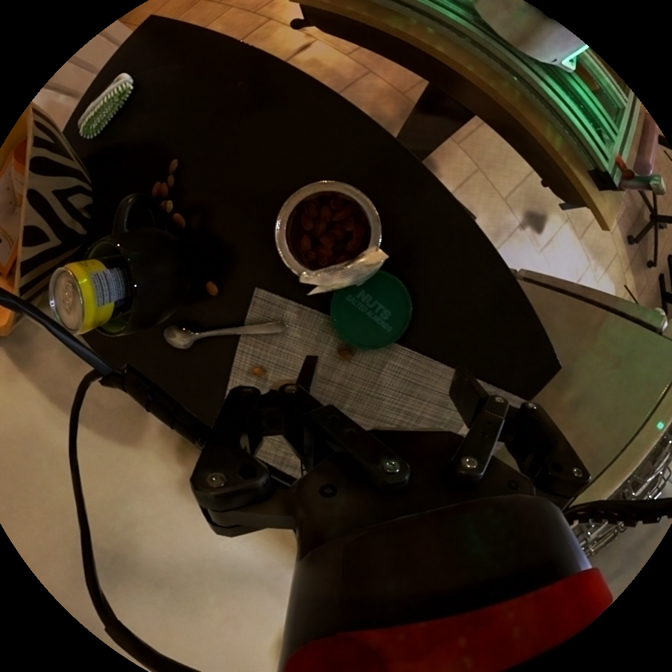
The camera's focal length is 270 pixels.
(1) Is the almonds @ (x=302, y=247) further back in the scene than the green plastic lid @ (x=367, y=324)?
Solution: No
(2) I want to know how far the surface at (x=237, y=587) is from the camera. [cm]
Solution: 23.0 cm or so.
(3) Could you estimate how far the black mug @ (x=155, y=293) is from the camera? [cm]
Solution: Looks like 19.1 cm.
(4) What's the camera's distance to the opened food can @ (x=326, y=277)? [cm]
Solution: 20.8 cm or so.
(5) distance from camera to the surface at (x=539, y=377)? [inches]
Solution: Around 12.3 in.
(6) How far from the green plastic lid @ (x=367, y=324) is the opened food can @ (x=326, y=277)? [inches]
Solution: It's about 3.5 in.
